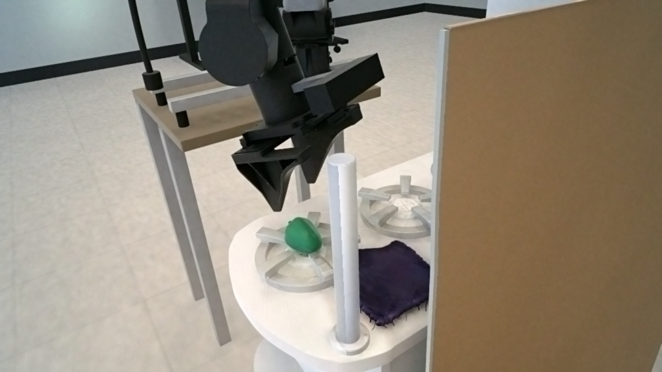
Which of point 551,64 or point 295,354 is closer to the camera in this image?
point 551,64

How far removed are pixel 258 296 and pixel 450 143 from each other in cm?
31.6

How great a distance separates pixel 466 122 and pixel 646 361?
828mm

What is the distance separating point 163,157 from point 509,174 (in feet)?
2.755

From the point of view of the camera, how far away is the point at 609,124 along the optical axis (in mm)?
394

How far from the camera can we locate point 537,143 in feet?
1.101

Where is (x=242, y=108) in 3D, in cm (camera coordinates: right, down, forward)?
(-16.2, -14.2, 77.9)

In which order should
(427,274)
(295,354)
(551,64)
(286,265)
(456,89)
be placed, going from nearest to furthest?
(456,89) < (551,64) < (295,354) < (427,274) < (286,265)

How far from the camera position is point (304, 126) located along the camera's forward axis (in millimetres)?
412

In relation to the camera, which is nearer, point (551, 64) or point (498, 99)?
point (498, 99)

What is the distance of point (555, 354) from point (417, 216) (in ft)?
0.766

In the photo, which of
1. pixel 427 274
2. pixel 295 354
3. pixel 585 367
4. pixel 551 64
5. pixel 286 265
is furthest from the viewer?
pixel 585 367

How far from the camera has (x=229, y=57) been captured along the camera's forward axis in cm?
34.7

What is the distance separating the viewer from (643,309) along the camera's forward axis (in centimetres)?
67.5

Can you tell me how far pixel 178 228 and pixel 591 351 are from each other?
35.26 inches

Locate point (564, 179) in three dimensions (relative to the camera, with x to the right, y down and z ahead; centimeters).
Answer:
(20.7, -0.5, 38.1)

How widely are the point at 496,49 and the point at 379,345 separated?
0.982 feet

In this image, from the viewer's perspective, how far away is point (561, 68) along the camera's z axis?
12.55 inches

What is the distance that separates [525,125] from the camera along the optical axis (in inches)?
12.52

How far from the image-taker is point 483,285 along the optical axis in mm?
366

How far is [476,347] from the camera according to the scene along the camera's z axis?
0.397 meters

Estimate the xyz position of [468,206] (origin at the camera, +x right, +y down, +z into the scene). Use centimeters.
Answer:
(10.0, 1.5, 31.3)

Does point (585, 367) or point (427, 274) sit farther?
point (585, 367)
